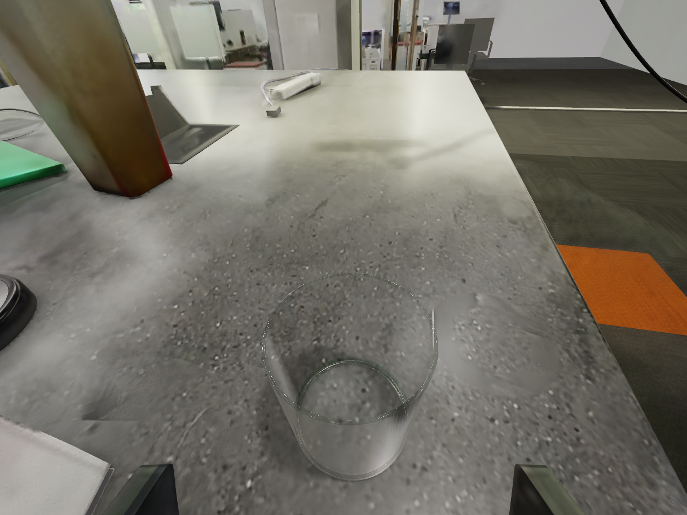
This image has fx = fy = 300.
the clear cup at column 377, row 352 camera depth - 0.207 metres
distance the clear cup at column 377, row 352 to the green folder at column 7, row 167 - 0.710 metres
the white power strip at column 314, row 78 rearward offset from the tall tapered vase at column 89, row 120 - 0.620 metres
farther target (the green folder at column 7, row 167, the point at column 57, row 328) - the green folder at column 7, row 167
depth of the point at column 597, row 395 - 0.201 metres
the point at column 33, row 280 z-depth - 0.306 metres
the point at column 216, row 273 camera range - 0.306 metres
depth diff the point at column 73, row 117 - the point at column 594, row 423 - 0.176 metres
